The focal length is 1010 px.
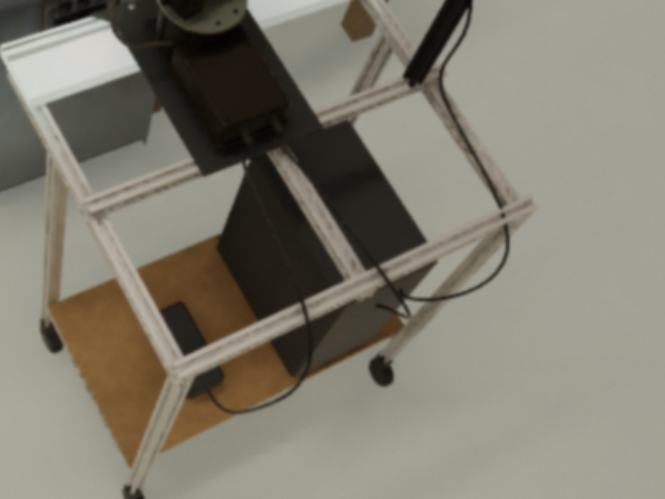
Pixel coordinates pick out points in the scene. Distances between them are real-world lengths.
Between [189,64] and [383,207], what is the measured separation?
0.37 metres

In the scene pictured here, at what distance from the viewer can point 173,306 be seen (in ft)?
4.99

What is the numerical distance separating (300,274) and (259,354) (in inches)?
9.26

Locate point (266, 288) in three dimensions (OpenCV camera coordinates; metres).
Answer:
(-0.099, 0.058, 1.503)

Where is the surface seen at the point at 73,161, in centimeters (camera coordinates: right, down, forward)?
(-29.3, -10.0, 113.1)

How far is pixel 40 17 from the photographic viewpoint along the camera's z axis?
53.72 inches

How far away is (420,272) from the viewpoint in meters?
1.37

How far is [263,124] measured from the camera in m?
1.15

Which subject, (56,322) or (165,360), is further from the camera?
(56,322)

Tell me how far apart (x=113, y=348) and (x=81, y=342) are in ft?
0.16

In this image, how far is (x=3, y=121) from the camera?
1535 millimetres

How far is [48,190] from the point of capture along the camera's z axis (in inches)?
48.07

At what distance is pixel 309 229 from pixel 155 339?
336 millimetres

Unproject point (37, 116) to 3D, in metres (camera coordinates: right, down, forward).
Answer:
(-0.338, -0.152, 1.144)

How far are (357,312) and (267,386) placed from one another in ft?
0.81

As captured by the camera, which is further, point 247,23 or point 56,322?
point 56,322

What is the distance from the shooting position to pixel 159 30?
115.4cm

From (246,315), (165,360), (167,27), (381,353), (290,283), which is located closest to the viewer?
(165,360)

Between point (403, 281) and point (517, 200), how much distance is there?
0.20m

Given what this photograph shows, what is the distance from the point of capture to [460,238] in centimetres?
120.2

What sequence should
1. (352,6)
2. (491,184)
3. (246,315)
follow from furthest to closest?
(352,6) → (246,315) → (491,184)

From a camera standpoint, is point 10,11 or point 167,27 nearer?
point 167,27

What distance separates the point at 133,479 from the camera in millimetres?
1483
